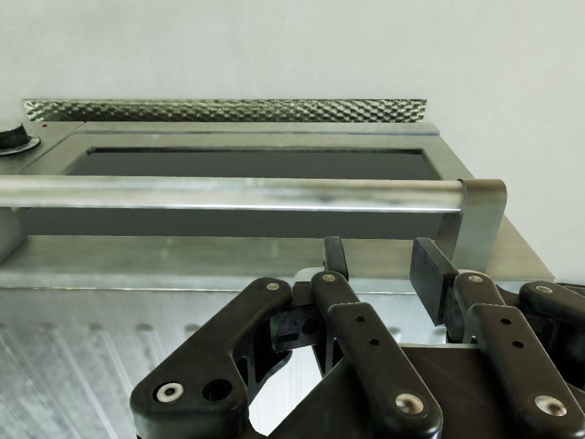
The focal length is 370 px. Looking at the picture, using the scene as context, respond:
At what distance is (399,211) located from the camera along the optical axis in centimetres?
18.4

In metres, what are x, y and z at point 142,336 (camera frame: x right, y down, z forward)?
(-0.089, 0.069, 0.220)

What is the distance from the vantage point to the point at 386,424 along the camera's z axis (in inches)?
2.57

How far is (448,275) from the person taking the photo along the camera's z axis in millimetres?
130

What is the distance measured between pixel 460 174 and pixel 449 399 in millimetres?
239

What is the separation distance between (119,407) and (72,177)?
0.176 meters

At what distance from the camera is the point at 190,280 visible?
19.4 centimetres

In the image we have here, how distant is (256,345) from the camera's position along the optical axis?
126 millimetres

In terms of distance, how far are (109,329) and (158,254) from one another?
58mm

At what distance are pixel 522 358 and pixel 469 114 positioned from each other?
0.377 metres

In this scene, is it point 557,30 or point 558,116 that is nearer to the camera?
point 557,30

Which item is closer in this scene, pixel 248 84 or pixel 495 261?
pixel 495 261

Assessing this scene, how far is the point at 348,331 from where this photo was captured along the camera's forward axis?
0.088 m

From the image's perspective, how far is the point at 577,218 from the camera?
0.471 metres

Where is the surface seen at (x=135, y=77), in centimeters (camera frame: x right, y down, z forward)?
(-16.2, -14.6, 38.6)

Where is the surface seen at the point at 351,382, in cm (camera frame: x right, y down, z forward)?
(1.3, 3.6, 8.2)

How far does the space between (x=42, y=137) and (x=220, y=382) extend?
358 millimetres

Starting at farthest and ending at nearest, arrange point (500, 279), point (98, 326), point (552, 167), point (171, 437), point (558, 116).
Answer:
point (552, 167) → point (558, 116) → point (98, 326) → point (500, 279) → point (171, 437)

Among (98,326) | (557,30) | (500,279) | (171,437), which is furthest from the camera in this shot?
(557,30)

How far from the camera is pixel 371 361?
3.09 inches

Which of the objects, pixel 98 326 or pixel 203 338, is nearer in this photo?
pixel 203 338

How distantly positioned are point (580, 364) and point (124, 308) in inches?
8.03

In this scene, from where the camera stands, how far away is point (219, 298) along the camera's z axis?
0.661 feet
